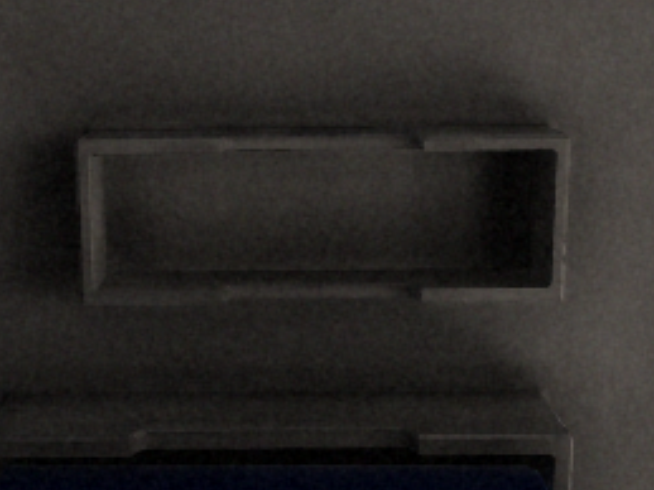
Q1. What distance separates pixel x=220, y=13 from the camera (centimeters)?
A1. 17.5 cm.

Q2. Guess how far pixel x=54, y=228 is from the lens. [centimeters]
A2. 17.8 cm.

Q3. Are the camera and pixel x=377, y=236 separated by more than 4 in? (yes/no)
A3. Yes.

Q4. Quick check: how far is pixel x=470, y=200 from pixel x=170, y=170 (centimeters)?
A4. 3.6 cm.

